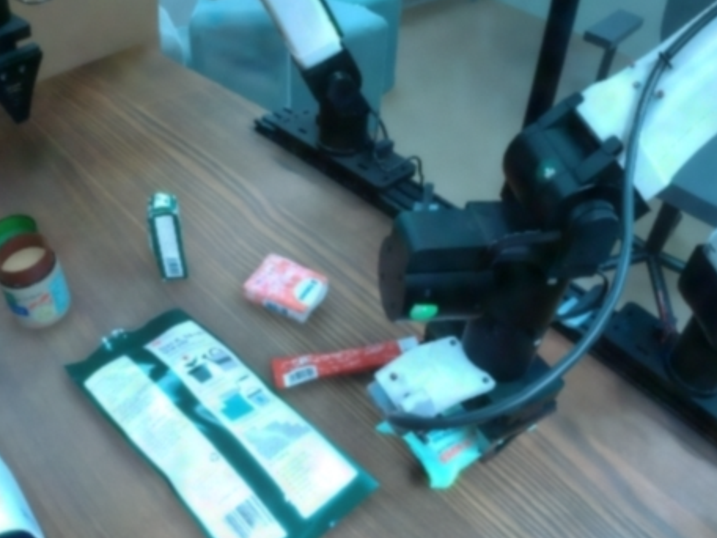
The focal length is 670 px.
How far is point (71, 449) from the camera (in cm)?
55.5
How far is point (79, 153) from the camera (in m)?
0.863
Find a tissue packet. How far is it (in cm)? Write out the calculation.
Pixel: (275, 293)
Endpoints: (253, 273), (317, 303)
Size in the image = sqrt((317 - 253)^2 + (303 - 273)^2) = 71 px
Physical size: about 7.4 cm
Distance from the camera = focal length * physical size / size in the image = 670 * 7.4 / 71 = 69.8 cm
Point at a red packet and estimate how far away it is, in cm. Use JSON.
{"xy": [371, 361], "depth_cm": 62.4}
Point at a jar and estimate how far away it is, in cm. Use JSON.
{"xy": [33, 287], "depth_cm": 60.1}
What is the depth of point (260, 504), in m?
0.510
